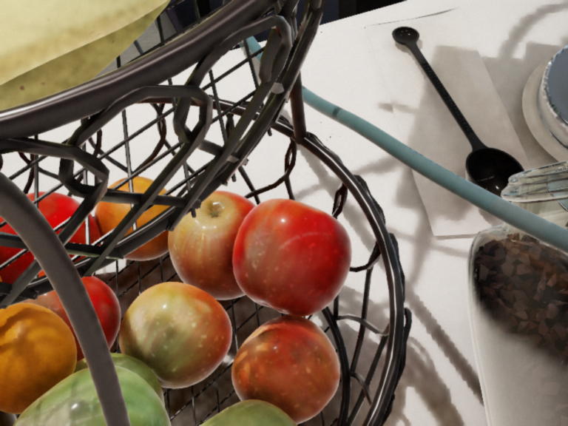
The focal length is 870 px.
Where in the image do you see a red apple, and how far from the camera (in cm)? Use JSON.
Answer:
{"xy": [291, 247], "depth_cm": 44.8}

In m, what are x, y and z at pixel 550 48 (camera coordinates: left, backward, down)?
(-0.211, -0.687, -0.130)

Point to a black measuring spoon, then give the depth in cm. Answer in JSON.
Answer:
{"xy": [501, 166], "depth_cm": 59.3}

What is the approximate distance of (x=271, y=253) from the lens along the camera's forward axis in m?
0.450

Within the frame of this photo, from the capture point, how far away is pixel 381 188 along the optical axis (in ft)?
1.989

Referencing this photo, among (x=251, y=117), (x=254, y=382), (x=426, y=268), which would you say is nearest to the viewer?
(x=251, y=117)

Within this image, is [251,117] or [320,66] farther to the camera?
[320,66]

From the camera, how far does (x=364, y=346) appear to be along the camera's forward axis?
52.7cm

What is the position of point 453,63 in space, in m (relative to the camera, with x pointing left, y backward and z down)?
(-0.133, -0.680, -0.117)

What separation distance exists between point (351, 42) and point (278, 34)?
0.505 meters

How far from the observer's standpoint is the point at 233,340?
536 millimetres

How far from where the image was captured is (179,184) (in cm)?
26.9

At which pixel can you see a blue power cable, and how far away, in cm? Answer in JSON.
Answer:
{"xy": [403, 151], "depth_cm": 42.9}

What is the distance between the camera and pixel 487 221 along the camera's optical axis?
0.579 metres

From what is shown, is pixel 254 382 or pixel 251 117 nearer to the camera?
pixel 251 117

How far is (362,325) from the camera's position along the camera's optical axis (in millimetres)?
483

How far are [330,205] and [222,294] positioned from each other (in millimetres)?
120

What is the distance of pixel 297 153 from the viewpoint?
63.2 cm

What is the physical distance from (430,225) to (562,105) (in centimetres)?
12.5

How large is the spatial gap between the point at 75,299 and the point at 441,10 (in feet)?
1.875
